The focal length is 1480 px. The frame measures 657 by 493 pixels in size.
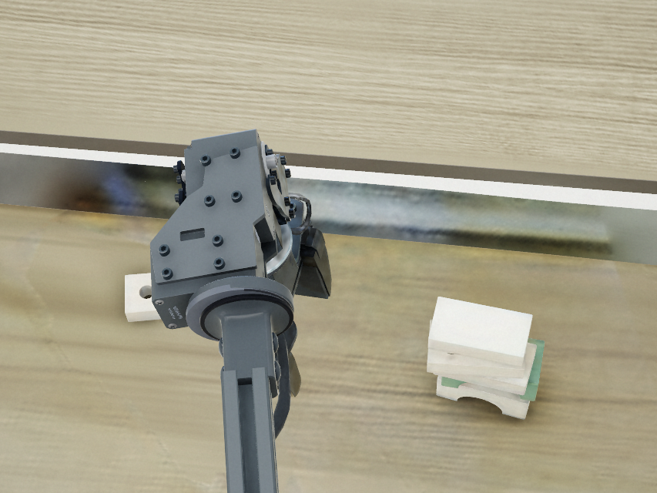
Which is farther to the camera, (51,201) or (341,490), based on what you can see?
(51,201)

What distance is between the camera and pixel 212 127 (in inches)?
36.51

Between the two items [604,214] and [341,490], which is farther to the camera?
[604,214]

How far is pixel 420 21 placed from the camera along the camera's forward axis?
0.960 metres

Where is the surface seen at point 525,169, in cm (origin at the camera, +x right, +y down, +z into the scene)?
(12.1, -4.7, 90.4)

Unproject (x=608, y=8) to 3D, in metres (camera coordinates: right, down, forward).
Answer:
(0.182, -0.154, 0.959)

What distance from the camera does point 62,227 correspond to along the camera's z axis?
3.455 ft

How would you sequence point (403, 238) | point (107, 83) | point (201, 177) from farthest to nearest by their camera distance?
point (403, 238) > point (107, 83) > point (201, 177)

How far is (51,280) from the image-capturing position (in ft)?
3.390

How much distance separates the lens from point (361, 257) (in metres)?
1.032

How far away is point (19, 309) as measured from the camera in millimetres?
1024

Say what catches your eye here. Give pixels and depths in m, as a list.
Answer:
- white rectangular block (491,323): 0.891 m

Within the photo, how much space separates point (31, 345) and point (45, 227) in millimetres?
92

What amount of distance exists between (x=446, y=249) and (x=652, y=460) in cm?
20.2

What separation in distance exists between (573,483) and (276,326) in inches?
14.58

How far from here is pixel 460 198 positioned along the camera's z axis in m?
1.055

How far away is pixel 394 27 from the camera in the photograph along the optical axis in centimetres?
95.8

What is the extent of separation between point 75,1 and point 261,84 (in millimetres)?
143
